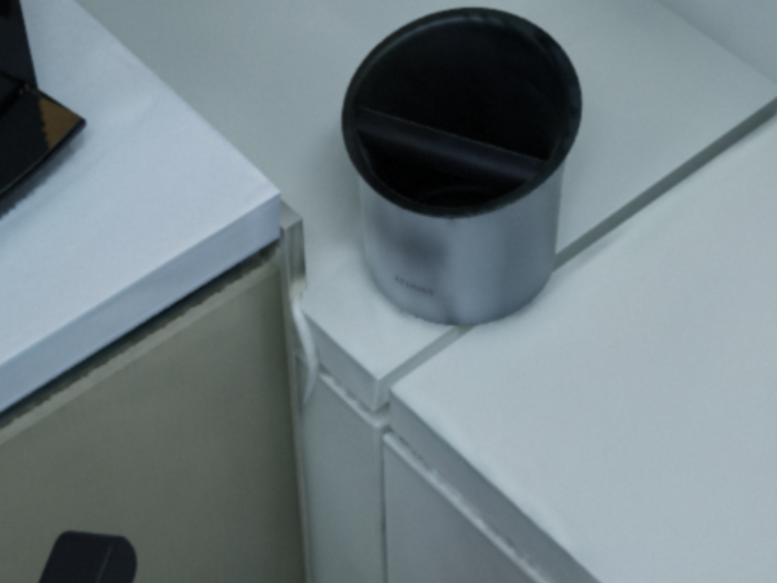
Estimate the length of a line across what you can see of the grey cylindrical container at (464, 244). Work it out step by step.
True span ≈ 14.3 cm
Edge pixels: (366, 252), (557, 237)
Apparent span = √((557 - 366)² + (252 - 237)²) = 192 px
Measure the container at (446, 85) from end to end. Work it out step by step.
True span ≈ 17.6 cm
Edge pixels: (379, 194), (544, 30)
Apparent span = √((544 - 379)² + (194 - 30)²) = 233 px
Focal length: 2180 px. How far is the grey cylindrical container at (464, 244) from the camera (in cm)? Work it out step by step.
Distance = focal length × true span / apparent span = 2180 × 14.3 / 192 = 162.4 cm
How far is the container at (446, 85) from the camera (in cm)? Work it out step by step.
Distance = focal length × true span / apparent span = 2180 × 17.6 / 233 = 164.7 cm
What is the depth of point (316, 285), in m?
1.668
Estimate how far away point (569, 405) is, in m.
1.584
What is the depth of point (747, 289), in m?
1.649
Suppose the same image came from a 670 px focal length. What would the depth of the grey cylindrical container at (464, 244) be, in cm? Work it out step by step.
Distance = focal length × true span / apparent span = 670 × 14.3 / 192 = 49.9 cm
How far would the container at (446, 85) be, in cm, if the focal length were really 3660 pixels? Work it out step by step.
Distance = focal length × true span / apparent span = 3660 × 17.6 / 233 = 276.5 cm
